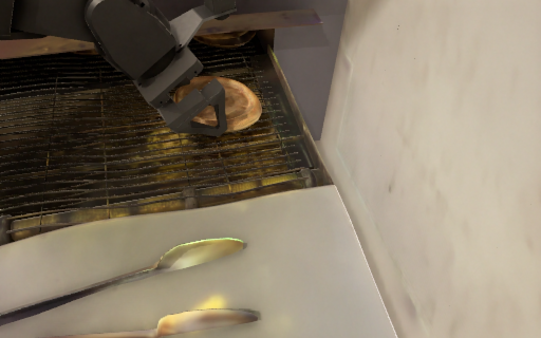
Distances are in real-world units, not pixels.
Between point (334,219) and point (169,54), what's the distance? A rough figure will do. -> about 23 centimeters
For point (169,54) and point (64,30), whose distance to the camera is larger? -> point (169,54)
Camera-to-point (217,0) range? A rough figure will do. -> about 44 centimeters
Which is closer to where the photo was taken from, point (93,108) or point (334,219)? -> point (334,219)
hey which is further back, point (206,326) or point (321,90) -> point (321,90)
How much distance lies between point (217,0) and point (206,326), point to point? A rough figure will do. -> about 31 centimeters
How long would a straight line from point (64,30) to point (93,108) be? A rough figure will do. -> about 26 centimeters
